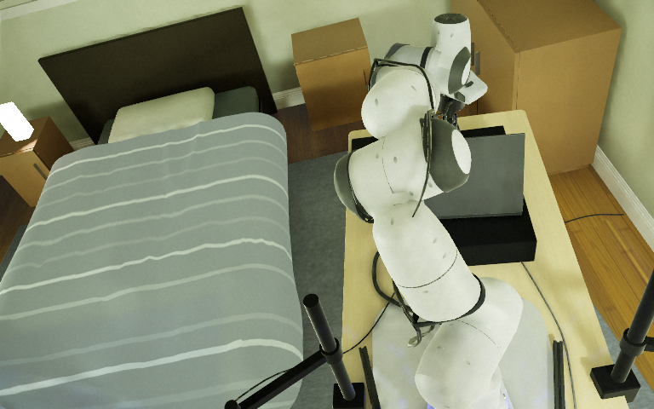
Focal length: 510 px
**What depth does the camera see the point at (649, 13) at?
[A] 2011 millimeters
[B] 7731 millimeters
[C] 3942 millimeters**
A

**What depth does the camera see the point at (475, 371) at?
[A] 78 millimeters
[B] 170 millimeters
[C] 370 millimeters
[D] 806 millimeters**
D

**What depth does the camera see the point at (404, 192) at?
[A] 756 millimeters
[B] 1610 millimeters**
A

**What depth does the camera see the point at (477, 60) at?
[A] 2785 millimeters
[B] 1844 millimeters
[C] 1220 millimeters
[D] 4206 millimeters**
A

